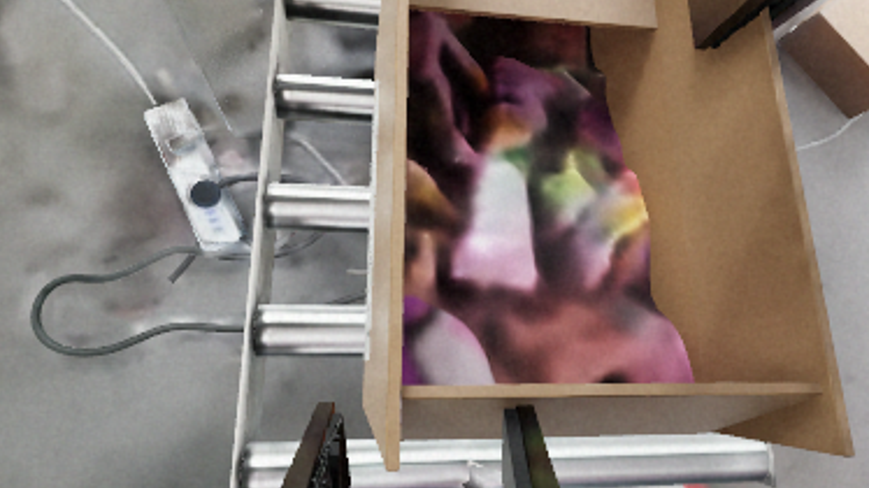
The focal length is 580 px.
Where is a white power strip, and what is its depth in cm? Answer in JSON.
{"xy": [207, 207], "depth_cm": 82.0}
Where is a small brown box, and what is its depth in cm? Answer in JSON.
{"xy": [842, 38], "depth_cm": 101.8}
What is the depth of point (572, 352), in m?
0.191
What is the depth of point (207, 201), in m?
0.813
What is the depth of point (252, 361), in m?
0.290
